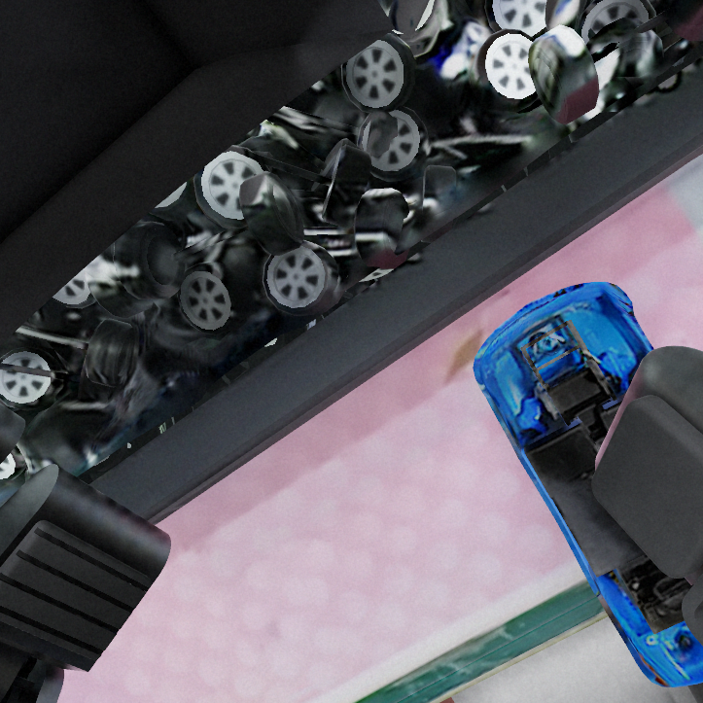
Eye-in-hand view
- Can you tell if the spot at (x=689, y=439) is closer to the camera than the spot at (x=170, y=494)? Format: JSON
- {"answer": true}
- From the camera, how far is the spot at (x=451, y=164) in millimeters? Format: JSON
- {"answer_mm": 173}
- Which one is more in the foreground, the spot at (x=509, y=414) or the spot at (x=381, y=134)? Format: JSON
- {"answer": "spot at (x=381, y=134)"}
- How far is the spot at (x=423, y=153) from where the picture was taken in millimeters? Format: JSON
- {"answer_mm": 178}
